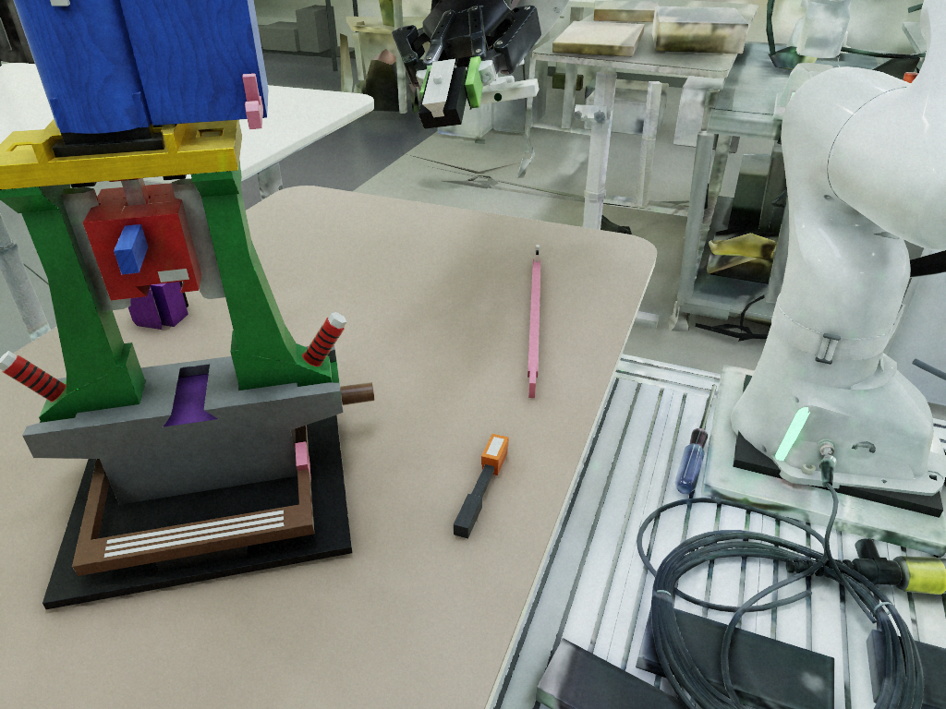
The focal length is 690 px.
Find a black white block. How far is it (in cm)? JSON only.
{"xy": [452, 102], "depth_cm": 55.1}
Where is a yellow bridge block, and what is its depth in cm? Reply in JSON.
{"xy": [175, 162], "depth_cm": 41.5}
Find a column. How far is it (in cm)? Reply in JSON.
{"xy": [229, 244], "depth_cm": 47.0}
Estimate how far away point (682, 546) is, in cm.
69.9
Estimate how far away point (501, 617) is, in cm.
47.5
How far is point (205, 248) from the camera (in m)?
0.48
